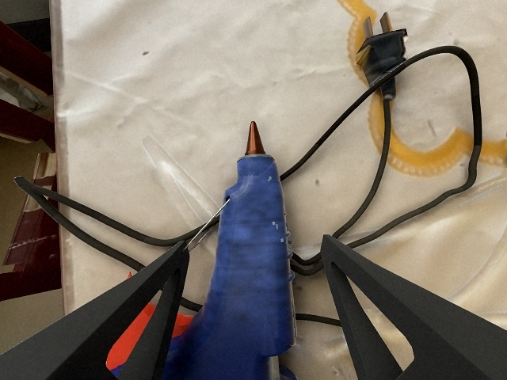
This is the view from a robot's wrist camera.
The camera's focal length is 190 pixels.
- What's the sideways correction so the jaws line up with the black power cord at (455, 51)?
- Right 12.8 centimeters.
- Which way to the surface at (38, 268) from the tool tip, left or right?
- Left.
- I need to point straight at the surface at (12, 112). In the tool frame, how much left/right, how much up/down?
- Left 37.5 centimeters and up 4.8 centimeters.
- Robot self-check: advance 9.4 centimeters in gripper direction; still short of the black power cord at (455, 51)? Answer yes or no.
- No.
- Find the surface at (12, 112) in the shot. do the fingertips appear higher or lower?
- Lower.
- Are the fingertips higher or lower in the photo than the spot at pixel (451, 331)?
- Higher.
